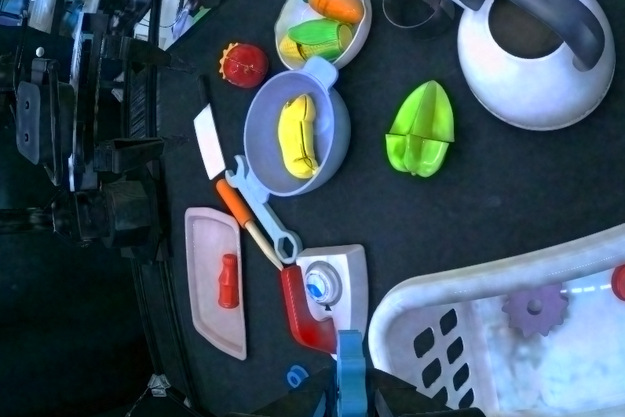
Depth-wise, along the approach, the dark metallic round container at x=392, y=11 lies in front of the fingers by 12.7 centimetres.
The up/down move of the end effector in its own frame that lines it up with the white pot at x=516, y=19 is 22.6 centimetres up.
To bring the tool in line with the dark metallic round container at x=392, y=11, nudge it right.
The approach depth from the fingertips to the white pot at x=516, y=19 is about 7.8 centimetres.
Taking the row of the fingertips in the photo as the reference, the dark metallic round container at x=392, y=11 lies above it.
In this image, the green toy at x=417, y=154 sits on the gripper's right.
